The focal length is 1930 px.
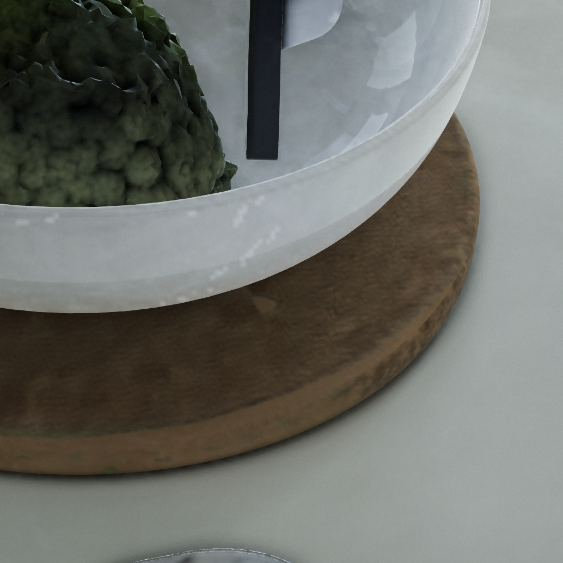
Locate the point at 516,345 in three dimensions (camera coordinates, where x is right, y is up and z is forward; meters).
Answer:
(0.052, -0.014, 0.426)

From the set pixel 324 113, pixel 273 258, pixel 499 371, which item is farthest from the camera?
pixel 324 113

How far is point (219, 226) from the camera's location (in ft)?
1.176

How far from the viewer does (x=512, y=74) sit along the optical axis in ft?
1.651

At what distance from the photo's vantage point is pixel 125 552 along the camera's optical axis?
1.233 feet

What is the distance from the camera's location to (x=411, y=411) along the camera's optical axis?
0.409 m

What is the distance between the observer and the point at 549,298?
0.438 meters

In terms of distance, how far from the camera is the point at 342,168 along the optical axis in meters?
0.365

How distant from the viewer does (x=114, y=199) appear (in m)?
0.390

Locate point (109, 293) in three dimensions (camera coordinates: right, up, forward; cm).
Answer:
(-3.3, -0.2, 37.0)

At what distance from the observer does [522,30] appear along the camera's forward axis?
0.519 metres

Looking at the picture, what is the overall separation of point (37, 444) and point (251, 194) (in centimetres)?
7.0

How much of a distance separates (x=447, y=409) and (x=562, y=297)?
1.84 inches

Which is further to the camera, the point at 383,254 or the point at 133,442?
the point at 383,254

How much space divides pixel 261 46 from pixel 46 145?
48 mm

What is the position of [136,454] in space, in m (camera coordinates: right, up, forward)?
(-0.029, -0.035, 0.386)

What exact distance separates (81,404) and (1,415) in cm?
1.6

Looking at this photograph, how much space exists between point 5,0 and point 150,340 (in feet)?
0.252

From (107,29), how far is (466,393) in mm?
108

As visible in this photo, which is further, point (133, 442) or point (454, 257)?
point (454, 257)

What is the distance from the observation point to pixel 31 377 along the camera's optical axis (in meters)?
0.396

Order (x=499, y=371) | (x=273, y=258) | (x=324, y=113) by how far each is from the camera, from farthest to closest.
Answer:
(x=324, y=113) → (x=499, y=371) → (x=273, y=258)
